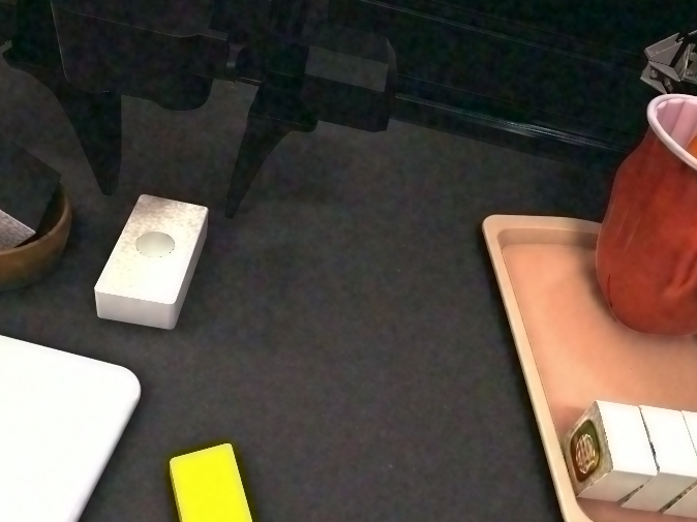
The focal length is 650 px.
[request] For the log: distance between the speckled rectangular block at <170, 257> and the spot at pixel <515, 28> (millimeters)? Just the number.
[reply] 456
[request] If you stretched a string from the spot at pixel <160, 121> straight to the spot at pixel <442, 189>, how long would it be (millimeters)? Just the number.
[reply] 193
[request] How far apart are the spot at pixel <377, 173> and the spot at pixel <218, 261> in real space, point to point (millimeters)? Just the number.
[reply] 139
